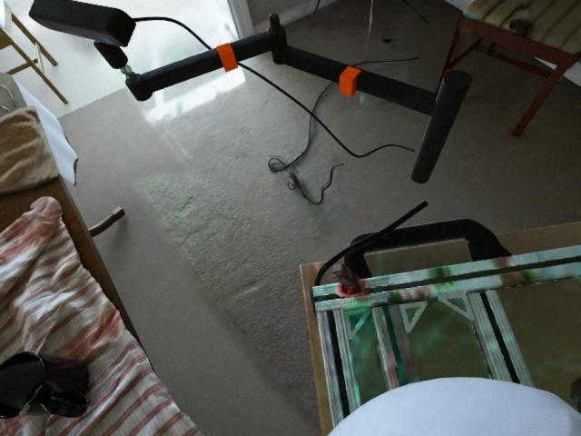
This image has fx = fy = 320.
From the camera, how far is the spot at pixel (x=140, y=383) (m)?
0.51
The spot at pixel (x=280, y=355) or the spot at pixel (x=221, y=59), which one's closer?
spot at pixel (x=221, y=59)
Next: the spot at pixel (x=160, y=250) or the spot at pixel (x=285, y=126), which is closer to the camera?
spot at pixel (x=160, y=250)
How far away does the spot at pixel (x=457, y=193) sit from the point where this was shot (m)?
1.46
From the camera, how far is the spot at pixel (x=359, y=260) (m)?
0.48
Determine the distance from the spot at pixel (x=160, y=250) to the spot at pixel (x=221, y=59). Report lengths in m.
1.23
